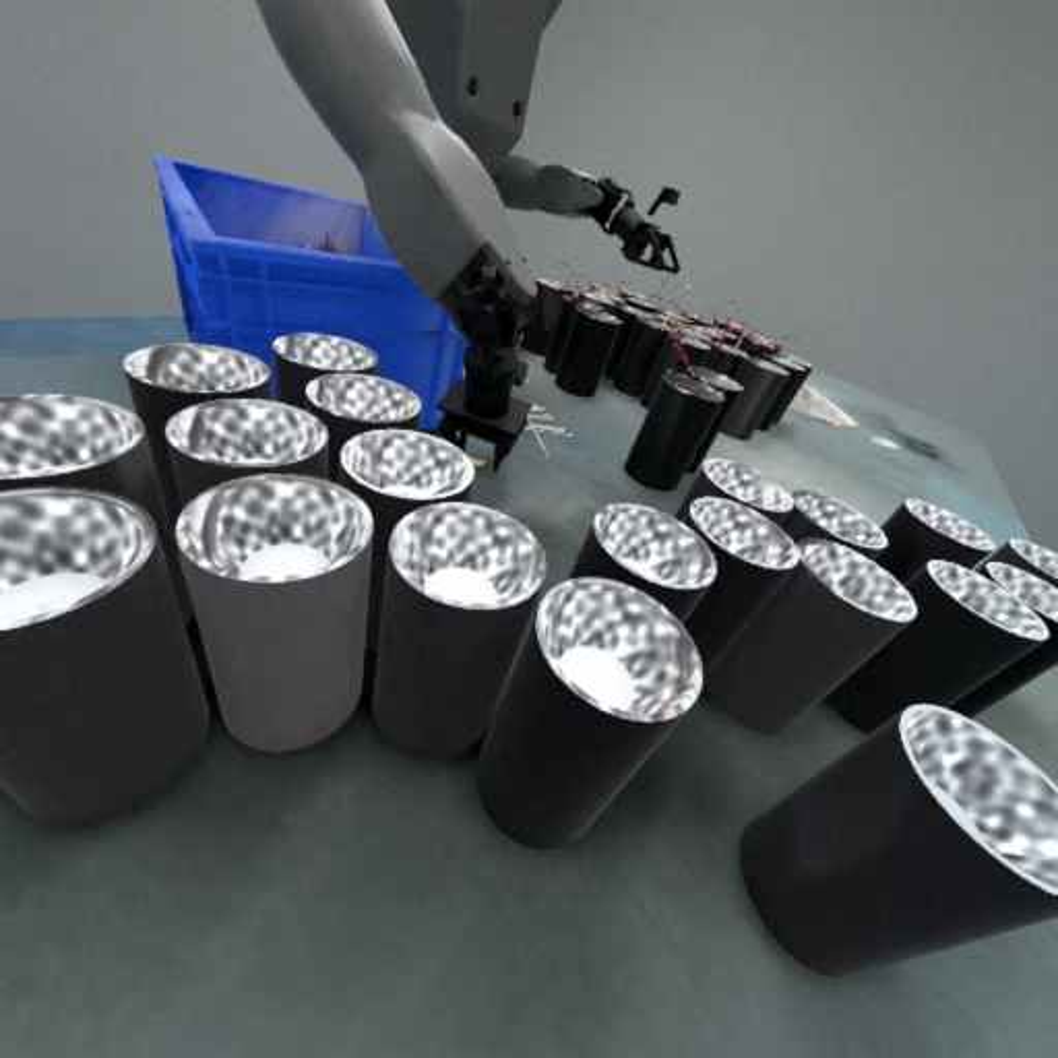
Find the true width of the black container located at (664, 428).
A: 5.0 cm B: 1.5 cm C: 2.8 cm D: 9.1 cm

D

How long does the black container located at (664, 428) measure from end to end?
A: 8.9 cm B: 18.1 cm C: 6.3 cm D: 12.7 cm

B

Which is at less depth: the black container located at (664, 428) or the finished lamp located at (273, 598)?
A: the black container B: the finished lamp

B

